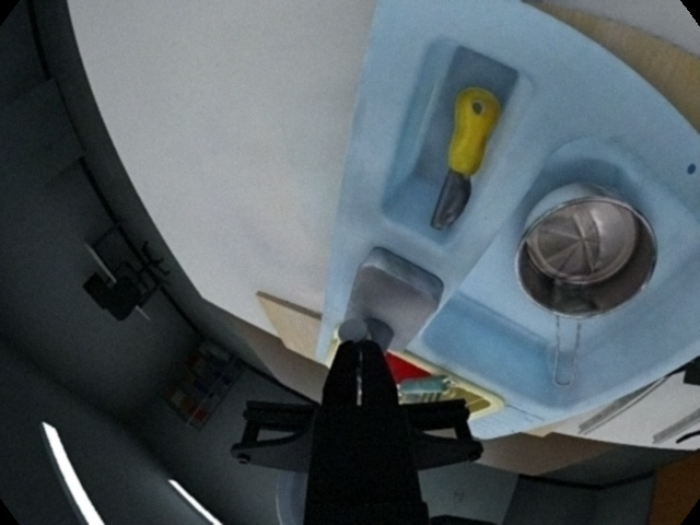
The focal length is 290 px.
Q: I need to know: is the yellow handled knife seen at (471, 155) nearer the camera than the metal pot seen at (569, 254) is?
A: Yep
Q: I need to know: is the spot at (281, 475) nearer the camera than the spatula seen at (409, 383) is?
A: Yep
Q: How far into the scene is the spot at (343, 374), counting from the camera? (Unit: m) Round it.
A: 0.12 m
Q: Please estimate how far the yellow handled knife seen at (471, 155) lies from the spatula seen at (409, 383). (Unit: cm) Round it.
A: 20 cm
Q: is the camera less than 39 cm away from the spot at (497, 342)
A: Yep
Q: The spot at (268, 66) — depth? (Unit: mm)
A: 215 mm
